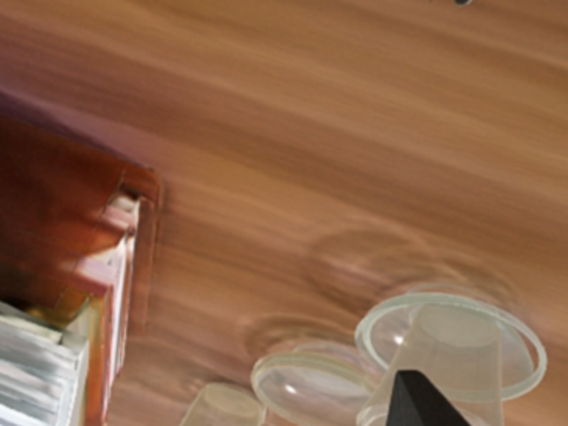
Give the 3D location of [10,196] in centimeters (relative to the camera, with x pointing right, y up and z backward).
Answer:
(-17.0, 1.0, -58.1)

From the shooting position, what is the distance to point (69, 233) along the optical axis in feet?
1.895

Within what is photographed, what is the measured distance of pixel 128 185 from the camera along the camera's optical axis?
62.2 centimetres

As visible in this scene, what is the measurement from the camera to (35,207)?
581 mm

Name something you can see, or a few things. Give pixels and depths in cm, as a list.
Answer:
- clear round dish [318,381]: 76.4 cm

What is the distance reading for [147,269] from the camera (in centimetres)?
70.4

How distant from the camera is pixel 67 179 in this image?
597 millimetres

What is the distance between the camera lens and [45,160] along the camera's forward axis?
0.600 metres

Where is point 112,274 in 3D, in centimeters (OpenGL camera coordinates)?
(-10.4, -3.7, -57.2)

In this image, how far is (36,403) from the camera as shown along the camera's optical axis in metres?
0.526

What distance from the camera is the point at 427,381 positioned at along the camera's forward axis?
0.121 m
